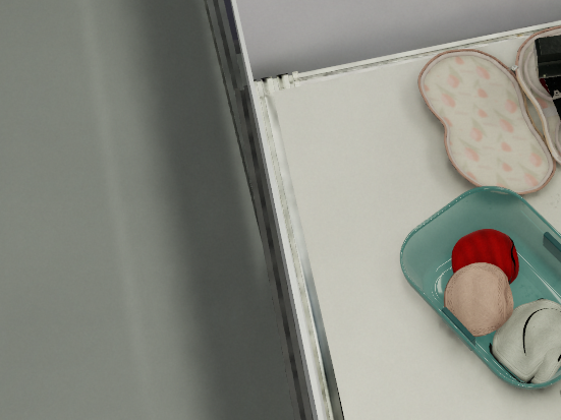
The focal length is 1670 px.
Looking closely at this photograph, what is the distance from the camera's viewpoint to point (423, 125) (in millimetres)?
3008

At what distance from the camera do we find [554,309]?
275.4 cm

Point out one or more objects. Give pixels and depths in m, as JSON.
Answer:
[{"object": "tulip print case", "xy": [481, 136], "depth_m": 2.936}, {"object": "white folded bra", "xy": [536, 324], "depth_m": 2.726}, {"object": "beige pink bra", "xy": [475, 304], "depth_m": 2.746}]

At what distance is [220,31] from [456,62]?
434mm

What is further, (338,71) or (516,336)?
(338,71)

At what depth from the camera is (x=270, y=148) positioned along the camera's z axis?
3043 millimetres

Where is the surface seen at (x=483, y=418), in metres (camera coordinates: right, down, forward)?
(0.328, 0.338, 2.702)

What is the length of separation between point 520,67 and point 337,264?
51.2cm

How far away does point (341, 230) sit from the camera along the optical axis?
2914mm

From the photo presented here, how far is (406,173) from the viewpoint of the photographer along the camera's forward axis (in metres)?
2.96

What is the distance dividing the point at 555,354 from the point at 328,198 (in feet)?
1.64

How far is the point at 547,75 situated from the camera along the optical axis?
2780 mm

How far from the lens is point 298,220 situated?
2.96m

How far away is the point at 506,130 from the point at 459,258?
28.2 centimetres

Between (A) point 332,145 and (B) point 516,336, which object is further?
(A) point 332,145

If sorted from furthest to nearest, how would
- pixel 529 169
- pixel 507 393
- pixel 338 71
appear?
pixel 338 71, pixel 529 169, pixel 507 393

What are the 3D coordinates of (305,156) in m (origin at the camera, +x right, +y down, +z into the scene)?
(0.046, -0.097, 3.002)

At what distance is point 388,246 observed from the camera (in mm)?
2887
